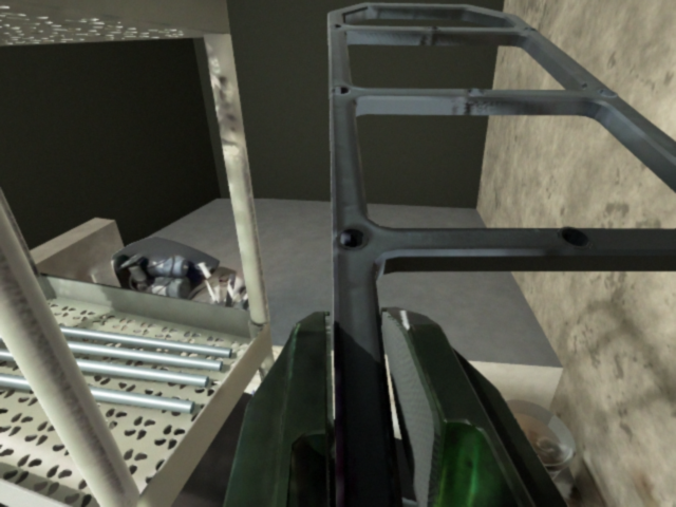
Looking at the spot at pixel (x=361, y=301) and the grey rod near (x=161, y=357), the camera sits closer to the spot at pixel (x=361, y=301).
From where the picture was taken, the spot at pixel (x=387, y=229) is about 12.8 cm away.
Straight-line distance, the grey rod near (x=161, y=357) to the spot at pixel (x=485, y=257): 28.9 cm.
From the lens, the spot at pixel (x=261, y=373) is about 34.7 cm away.
